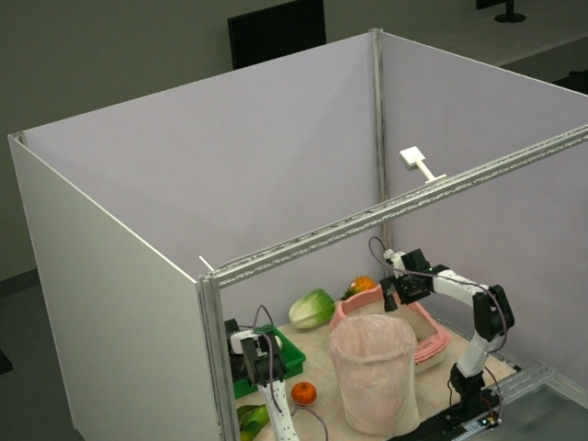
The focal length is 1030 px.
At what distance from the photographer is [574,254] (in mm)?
2925

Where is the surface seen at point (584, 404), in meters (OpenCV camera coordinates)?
(0.851, 0.539, 3.013)

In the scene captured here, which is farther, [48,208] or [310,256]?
[310,256]

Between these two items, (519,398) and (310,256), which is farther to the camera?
(310,256)

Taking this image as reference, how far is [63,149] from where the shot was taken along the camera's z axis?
2.896 meters

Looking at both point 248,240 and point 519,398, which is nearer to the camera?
point 519,398

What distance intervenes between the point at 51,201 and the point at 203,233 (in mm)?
705

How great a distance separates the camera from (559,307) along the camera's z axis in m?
3.055

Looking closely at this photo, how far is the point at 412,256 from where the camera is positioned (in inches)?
118.64

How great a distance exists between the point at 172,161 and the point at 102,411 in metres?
0.764

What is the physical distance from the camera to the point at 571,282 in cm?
297.5

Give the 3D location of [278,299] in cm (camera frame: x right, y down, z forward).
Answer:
(-5.2, 27.0, 353.8)

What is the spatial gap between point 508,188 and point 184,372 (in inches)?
51.03

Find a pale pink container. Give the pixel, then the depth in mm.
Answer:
(361,370), 2825 mm

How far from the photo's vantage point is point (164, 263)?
209.9 cm

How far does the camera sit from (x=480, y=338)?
2.831 meters

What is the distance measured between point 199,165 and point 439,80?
784mm

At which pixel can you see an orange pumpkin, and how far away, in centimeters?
(302, 390), 310.8 centimeters

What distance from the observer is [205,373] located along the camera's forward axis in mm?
2107
